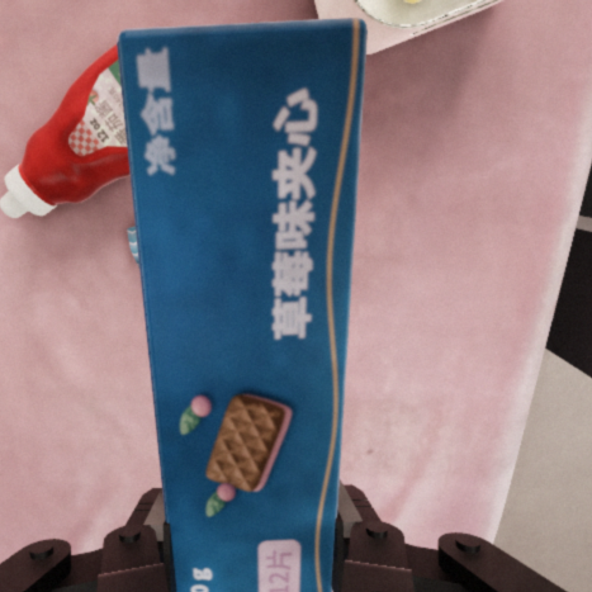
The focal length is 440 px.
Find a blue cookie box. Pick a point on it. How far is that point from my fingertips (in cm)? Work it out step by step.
Where the fingertips would meet: pixel (252, 506), depth ≈ 14.3 cm
Blue cookie box: pixel (250, 135), depth ≈ 8.2 cm
Forward = object depth - fingertip depth = 8.2 - 14.3 = -6.1 cm
Right of the fingertips ≈ -0.2 cm
Down from the fingertips ≈ -9.7 cm
Total distance = √(forward² + right² + down²) = √((-6.1)² + (-0.2)² + (-9.7)²) = 11.5 cm
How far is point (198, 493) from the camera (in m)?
0.109
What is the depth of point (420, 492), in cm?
47.1
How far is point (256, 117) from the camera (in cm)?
8.1
